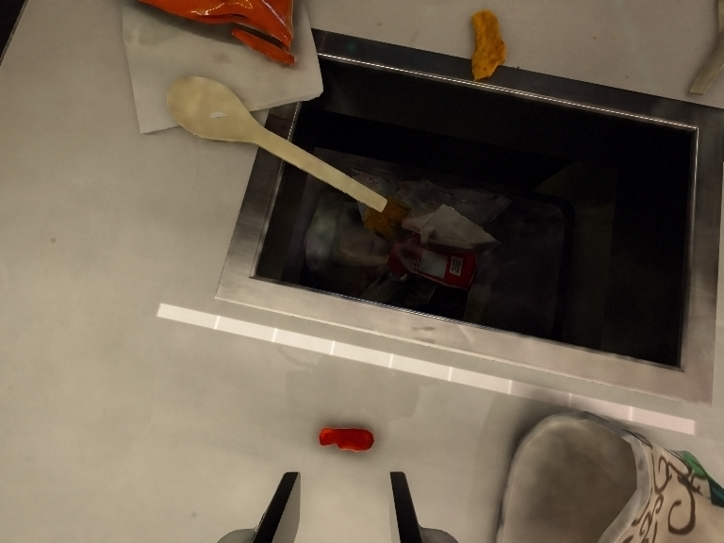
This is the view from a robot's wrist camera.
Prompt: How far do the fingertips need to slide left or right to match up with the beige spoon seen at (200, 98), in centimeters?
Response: 9.4 cm left, approximately.

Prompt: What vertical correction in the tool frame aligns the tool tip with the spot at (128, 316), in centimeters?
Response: The gripper's vertical error to the spot at (128, 316), expressed in its own frame, is 7.4 cm up.

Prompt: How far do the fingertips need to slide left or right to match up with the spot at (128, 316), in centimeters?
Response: 12.8 cm left, approximately.

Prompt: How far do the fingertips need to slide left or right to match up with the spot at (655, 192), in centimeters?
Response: 21.5 cm right, approximately.

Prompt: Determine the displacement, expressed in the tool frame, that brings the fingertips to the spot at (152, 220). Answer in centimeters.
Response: You'd move 12.0 cm left, 13.2 cm up and 3.1 cm forward.

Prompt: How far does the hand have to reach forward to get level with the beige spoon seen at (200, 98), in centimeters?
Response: About 2.6 cm along the axis.

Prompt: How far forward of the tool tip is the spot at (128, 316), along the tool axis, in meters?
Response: 0.031 m or so.

